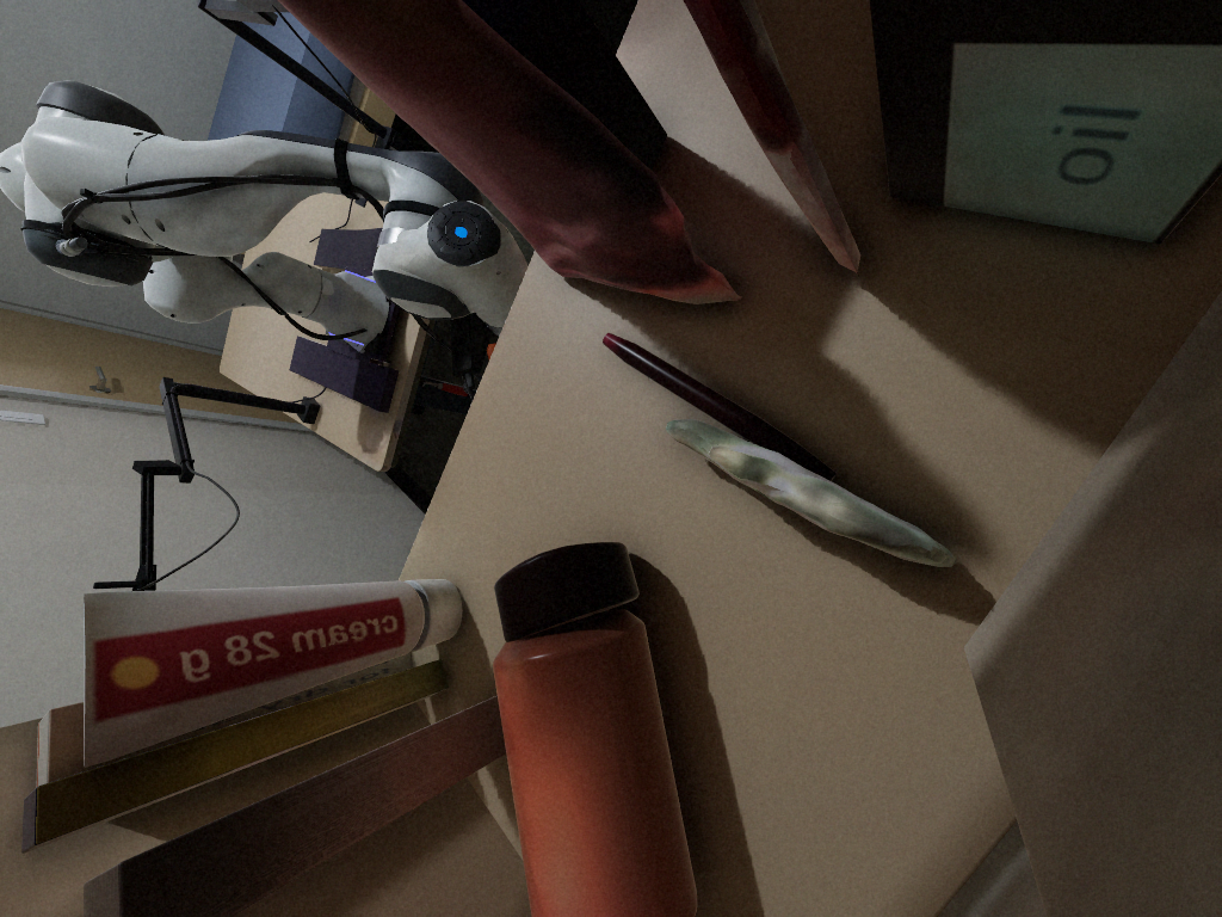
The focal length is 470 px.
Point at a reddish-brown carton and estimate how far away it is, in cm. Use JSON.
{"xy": [283, 829], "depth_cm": 11.8}
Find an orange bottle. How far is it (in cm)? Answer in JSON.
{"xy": [592, 829], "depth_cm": 12.6}
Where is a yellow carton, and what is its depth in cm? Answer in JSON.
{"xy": [41, 824], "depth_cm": 12.3}
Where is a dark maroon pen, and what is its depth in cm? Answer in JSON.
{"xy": [726, 412], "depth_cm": 15.7}
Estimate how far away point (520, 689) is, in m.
0.138
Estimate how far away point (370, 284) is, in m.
1.073
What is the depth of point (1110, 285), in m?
0.112
